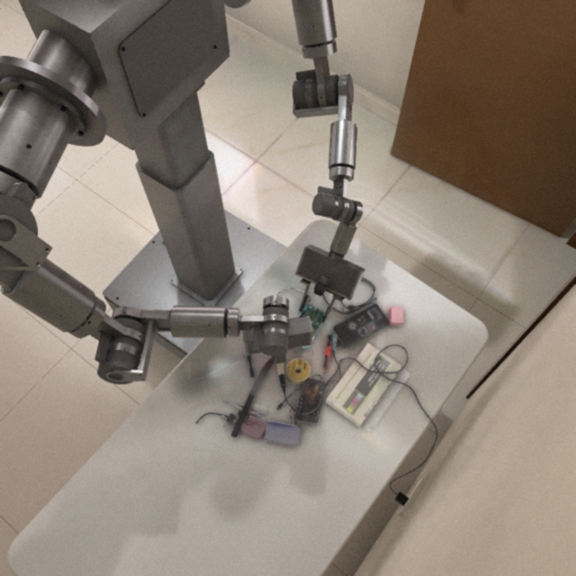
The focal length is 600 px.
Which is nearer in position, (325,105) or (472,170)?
(325,105)

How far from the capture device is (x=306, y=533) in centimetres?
141.0

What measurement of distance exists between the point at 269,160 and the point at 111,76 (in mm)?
1805

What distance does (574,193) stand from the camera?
7.808 ft

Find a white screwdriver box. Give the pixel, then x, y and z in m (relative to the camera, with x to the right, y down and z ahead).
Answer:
(359, 393), at (0.182, 0.270, 1.533)

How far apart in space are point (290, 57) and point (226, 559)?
2442mm

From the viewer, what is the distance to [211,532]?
1413mm

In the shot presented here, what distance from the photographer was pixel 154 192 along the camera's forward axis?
155.8 centimetres

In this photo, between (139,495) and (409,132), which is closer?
(139,495)

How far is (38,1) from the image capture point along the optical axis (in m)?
0.989

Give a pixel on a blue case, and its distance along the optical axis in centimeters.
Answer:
(283, 430), 150.5 centimeters

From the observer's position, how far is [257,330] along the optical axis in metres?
1.278

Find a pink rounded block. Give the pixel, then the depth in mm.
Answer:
[254,425], 1516 mm

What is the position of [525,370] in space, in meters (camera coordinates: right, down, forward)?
(0.504, 0.175, 1.279)

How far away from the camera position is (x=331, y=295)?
1685mm

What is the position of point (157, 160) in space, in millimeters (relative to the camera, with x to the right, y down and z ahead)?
(-306, -299, 1414)

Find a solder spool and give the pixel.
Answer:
[292, 365]

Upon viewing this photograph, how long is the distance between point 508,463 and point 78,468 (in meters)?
1.801

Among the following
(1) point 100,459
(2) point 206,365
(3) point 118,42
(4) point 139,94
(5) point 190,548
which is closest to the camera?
(3) point 118,42

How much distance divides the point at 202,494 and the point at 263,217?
1478mm

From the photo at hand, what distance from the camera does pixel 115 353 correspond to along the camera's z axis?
47.54 inches
